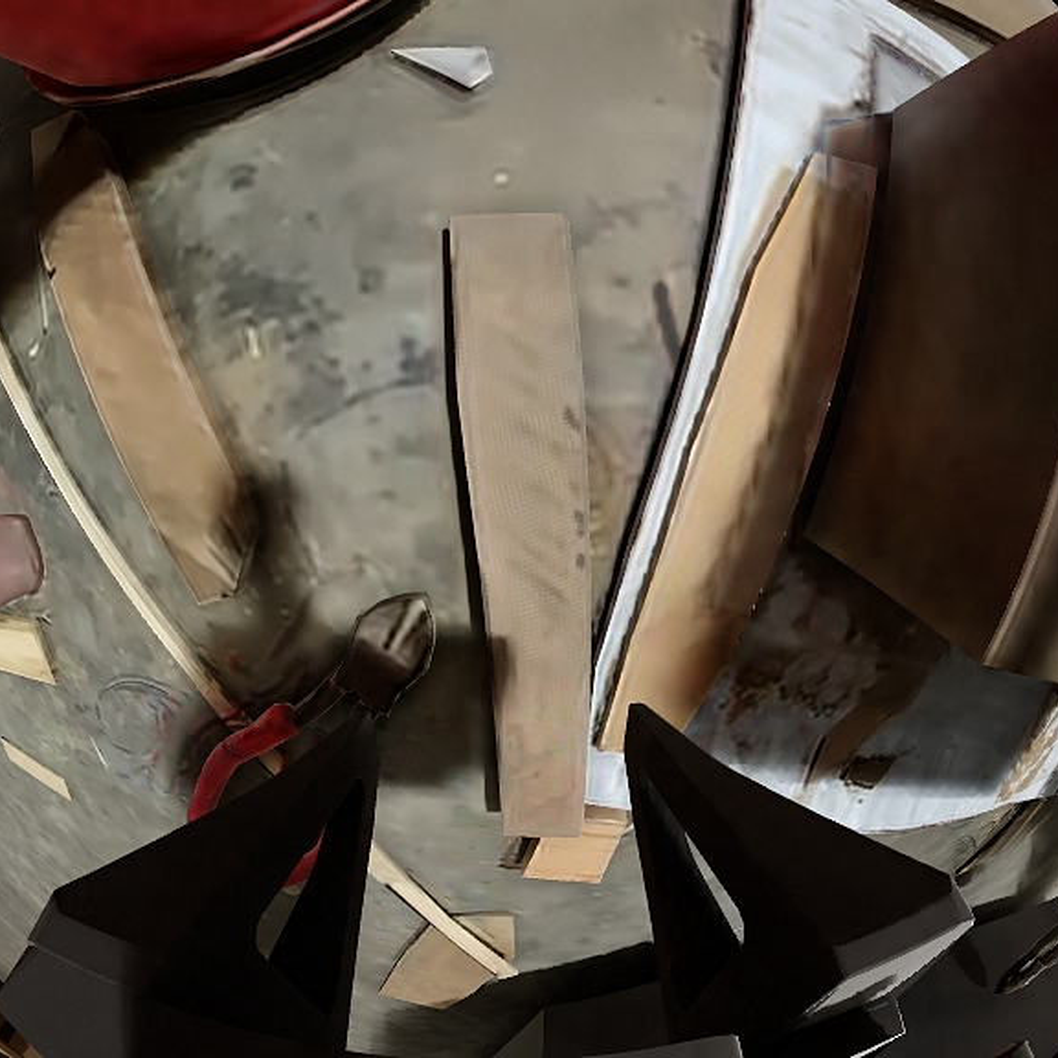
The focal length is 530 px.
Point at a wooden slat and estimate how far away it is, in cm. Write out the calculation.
Position in the image: (502, 338)
Edge pixels: (474, 528), (589, 521)
Span in the image = √((589 - 474)² + (528 - 521)²) = 115 px
Physical span ≈ 3.6 cm
Distance from the camera = focal length × physical span / span in the image = 530 × 3.6 / 115 = 16.6 cm
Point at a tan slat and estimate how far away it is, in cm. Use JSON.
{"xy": [781, 416], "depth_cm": 15.0}
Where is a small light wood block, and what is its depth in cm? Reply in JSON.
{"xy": [546, 864], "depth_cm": 21.1}
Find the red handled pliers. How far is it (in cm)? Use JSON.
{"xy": [392, 638], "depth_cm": 18.5}
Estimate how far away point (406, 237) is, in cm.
15.5
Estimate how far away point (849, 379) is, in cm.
14.9
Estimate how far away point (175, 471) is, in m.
0.174
